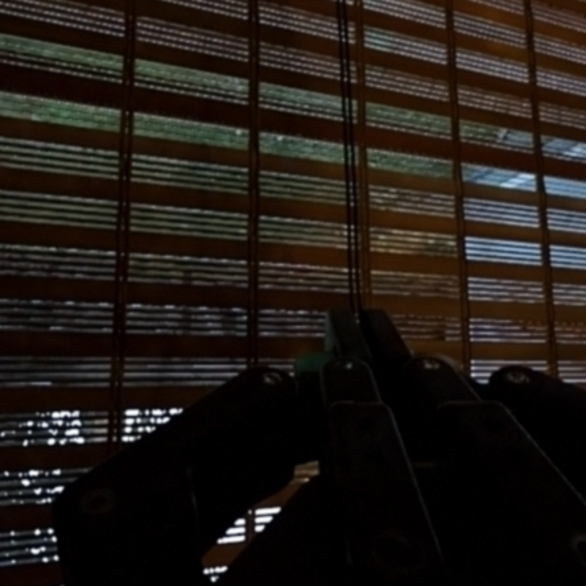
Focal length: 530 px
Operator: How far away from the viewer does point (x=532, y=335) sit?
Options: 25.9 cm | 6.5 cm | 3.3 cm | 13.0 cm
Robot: 25.9 cm
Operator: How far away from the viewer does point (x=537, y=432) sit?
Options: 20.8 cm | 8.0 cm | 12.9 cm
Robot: 12.9 cm
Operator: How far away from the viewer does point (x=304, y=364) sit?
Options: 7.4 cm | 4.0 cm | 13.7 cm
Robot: 13.7 cm
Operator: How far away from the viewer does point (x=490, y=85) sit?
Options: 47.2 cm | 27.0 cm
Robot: 27.0 cm
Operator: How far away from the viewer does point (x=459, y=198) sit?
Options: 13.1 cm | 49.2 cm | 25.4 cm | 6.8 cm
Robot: 25.4 cm
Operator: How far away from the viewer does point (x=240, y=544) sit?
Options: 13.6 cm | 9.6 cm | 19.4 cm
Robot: 19.4 cm
